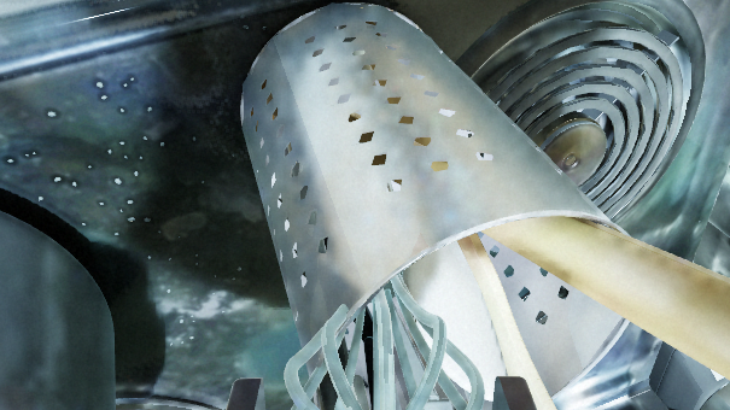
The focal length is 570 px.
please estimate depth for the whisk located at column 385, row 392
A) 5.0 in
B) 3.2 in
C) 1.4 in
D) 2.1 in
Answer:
A
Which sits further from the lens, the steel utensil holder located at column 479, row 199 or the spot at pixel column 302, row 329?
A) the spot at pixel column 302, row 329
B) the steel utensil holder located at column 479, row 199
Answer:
A
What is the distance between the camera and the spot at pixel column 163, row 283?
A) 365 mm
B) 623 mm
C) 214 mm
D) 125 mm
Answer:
A
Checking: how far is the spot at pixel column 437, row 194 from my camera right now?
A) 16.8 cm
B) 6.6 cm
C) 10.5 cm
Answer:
A
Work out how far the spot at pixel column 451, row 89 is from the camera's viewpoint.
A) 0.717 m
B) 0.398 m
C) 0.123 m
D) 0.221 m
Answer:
D
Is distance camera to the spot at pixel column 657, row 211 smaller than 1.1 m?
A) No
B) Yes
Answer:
B
